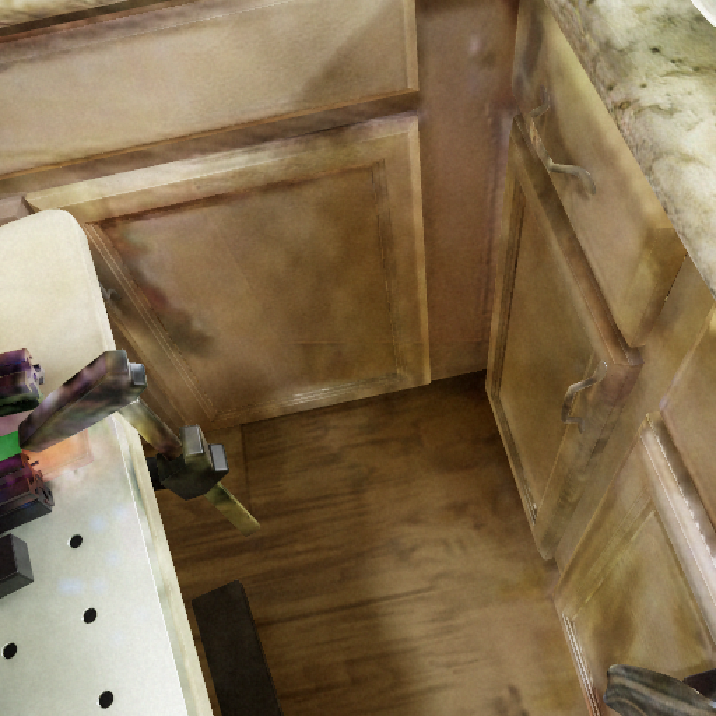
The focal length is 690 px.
Which sits further from the lens, point <439, 340> or point <544, 276>?
Answer: point <439, 340>
distance from camera to point <473, 518>? Report lengths in inches. No need to be exact. Just the number.
Answer: 47
What's the range from the camera to the cabinet door near <234, 242>? Report lengths in inches. No need to be exact. Just the number.
Answer: 33
For this image, determine the depth of point <663, 309>. Report lengths in inches. No need to be exact. Just the number.
Answer: 20
How far off is point <539, 271> from whoever took this picture? Report lengths in inches. No need to be exact. Just the number.
Answer: 30
What's the range from the camera to point <59, 494>? Report lengths in inches. No need to be exact. Just the number.
Answer: 14
What's the distance to point <583, 652> from the camera position? Report lengths in inches. No need to be exact. Just the number.
Answer: 36
